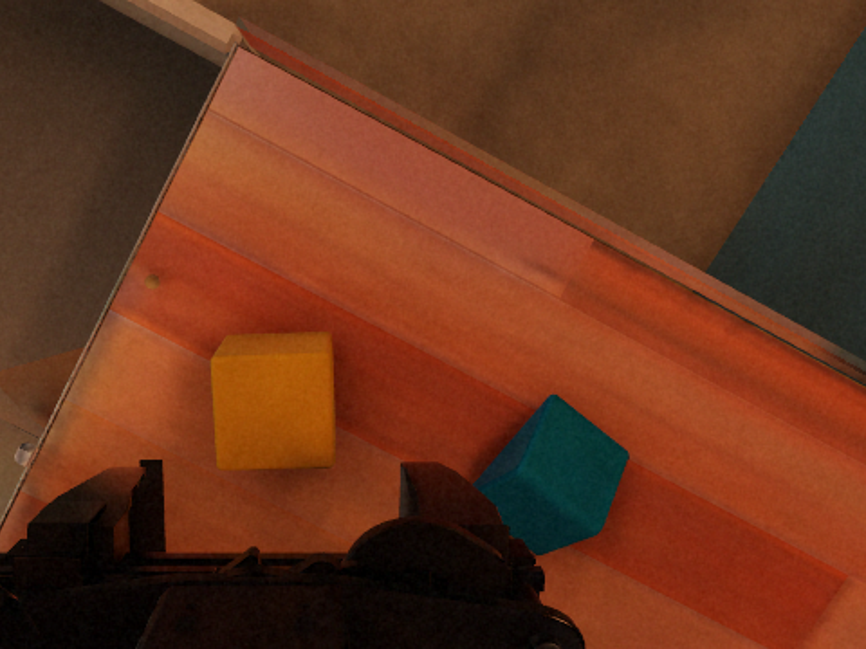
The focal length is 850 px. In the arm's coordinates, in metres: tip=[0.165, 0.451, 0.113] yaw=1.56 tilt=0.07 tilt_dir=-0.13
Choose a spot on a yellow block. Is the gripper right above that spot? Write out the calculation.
Yellow block: pixel (282, 426)
Going straight down, the gripper lands at: (290, 447)
Offset right in the picture ≈ 0.000 m
Offset up in the picture ≈ 0.015 m
Picture right, in the arm's axes = (cos(yaw), sin(yaw)) = (cos(1.56), sin(1.56)) = (0.011, 1.000)
Picture up, in the arm's axes = (-sin(yaw), cos(yaw)) = (-1.000, 0.011)
Move = offset right × picture right + offset up × picture up = 0.000 × (0.011, 1.000) + 0.015 × (-1.000, 0.011) = (-0.015, 0.000) m
New position = tip + move = (0.165, 0.451) + (-0.015, 0.000) = (0.150, 0.451) m
Length of the move = √((-0.015)² + 0.000²) = 0.015 m
Lined up (within 0.02 m)? 0.015 < 0.02, so yes
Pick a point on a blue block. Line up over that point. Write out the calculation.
Blue block: pixel (531, 482)
Going straight down, the gripper lands at: (290, 447)
Offset right in the picture ≈ 0.064 m
Offset up in the picture ≈ -0.003 m
Picture right, in the arm's axes = (cos(yaw), sin(yaw)) = (cos(1.56), sin(1.56)) = (0.011, 1.000)
Picture up, in the arm's axes = (-sin(yaw), cos(yaw)) = (-1.000, 0.011)
Move = offset right × picture right + offset up × picture up = 0.064 × (0.011, 1.000) + (-0.003) × (-1.000, 0.011) = (0.004, 0.064) m
New position = tip + move = (0.165, 0.451) + (0.004, 0.064) = (0.169, 0.515) m
Length of the move = √(0.004² + 0.064²) = 0.064 m
Lined up before the move (within 0.02 m)? 0.064 ≥ 0.02, so no
